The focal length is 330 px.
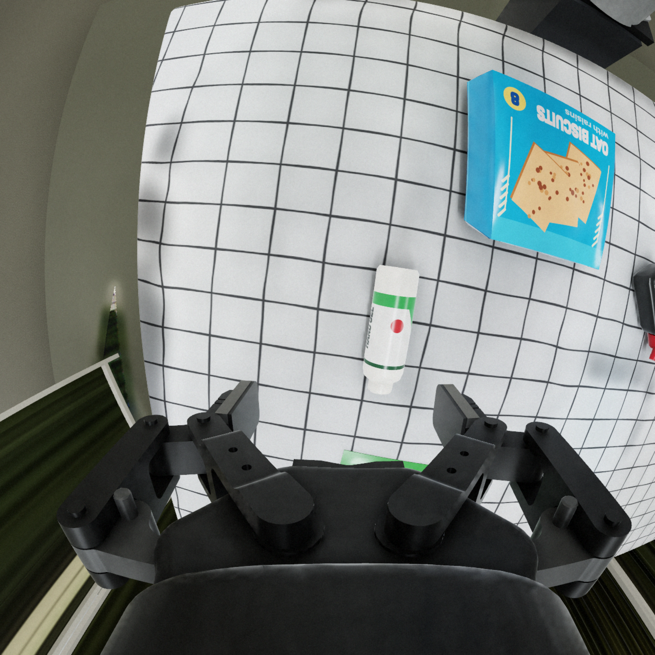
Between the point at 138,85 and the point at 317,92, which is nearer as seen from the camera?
the point at 317,92

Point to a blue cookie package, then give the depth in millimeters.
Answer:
[539, 181], 194 millimeters

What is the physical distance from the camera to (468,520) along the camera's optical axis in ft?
0.196

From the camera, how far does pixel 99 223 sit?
95.8 cm

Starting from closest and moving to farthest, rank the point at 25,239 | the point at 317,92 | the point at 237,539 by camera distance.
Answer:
the point at 237,539, the point at 317,92, the point at 25,239

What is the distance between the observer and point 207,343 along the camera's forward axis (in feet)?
0.919

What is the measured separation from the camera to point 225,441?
0.083 m

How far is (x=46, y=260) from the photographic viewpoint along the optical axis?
996 mm

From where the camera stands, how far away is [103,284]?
1005mm

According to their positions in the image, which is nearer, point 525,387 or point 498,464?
point 498,464

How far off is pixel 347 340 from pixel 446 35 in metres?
0.308

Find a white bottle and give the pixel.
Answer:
(399, 298)

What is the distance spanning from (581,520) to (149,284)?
32.5cm

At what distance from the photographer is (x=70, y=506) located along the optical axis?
5.1 cm

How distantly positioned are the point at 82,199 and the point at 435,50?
127.9cm

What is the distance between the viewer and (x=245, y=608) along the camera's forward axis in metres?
0.021

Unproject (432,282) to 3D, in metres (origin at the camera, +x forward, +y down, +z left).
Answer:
(0.260, -0.037, -0.086)

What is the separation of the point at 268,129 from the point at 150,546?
0.283 metres

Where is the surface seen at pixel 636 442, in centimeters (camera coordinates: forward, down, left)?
(28.6, 15.6, -42.0)
